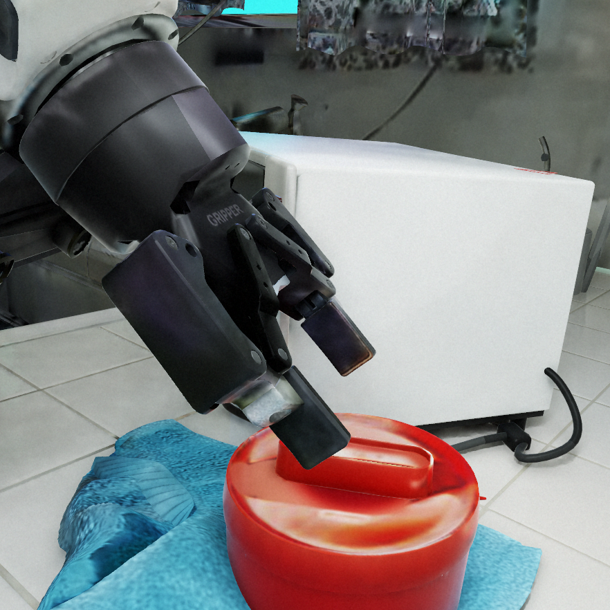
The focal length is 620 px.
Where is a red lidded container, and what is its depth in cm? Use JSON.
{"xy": [411, 505], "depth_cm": 28.0}
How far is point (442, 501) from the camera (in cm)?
28.6
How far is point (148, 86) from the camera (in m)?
0.23
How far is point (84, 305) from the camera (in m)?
1.01
